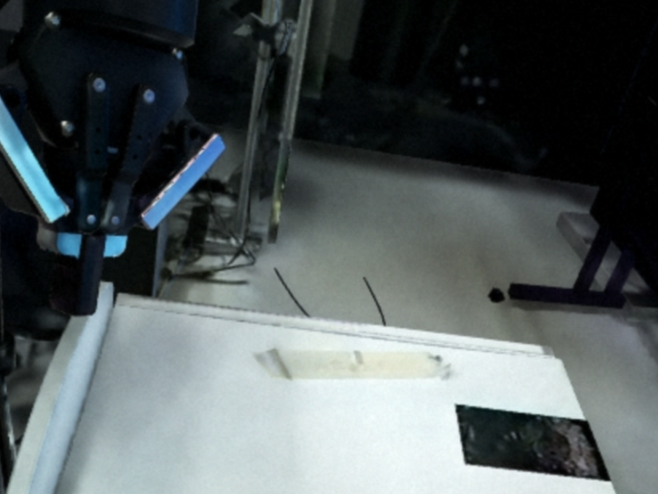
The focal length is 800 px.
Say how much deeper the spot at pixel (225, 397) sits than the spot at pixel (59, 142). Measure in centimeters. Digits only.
11.5
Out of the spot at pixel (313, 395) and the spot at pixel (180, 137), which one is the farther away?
spot at pixel (313, 395)
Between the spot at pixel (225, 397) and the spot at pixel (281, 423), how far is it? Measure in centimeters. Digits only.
3.6
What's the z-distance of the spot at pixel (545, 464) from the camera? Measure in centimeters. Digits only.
46.2
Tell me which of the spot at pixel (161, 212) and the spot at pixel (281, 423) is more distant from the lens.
spot at pixel (281, 423)
